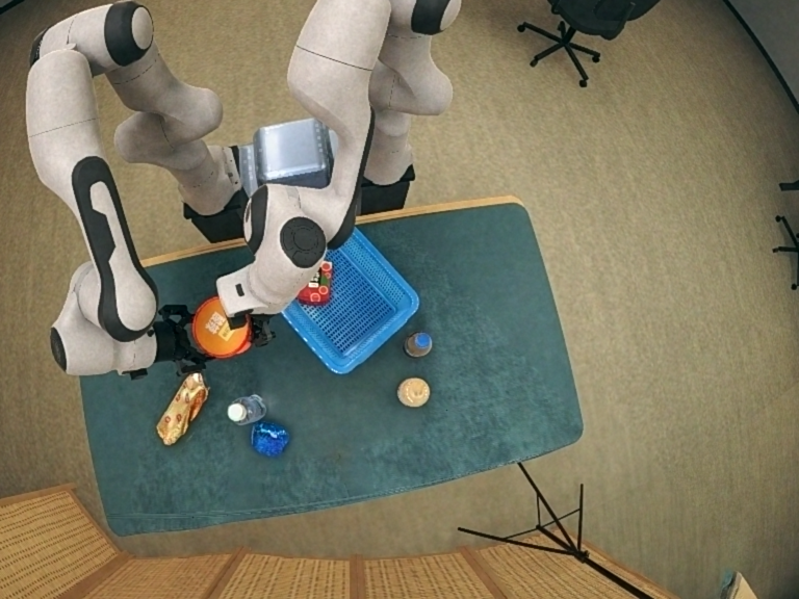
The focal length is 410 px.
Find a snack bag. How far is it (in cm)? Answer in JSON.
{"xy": [179, 411], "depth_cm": 88.9}
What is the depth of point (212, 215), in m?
1.054
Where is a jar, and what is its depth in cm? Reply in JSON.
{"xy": [412, 392], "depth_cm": 92.1}
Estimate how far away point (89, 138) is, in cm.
39.6
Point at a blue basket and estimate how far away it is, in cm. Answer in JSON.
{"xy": [317, 345], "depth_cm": 90.7}
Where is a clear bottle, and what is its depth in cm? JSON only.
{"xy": [251, 406], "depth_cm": 83.4}
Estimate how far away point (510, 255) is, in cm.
112.5
